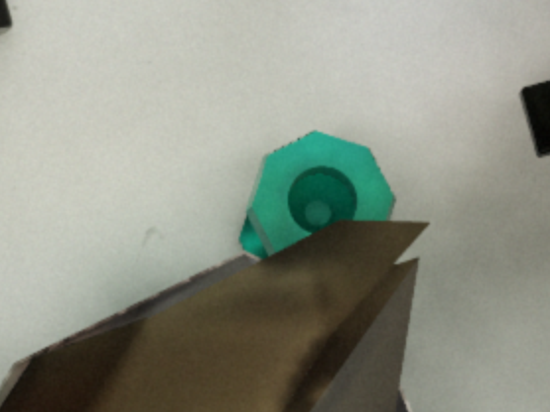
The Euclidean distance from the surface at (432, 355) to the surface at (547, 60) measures 31 centimetres.
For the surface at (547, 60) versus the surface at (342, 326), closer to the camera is the surface at (342, 326).
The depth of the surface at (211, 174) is 439 centimetres.
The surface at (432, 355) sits 437 centimetres from the camera.
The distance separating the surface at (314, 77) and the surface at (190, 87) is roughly 12 centimetres.
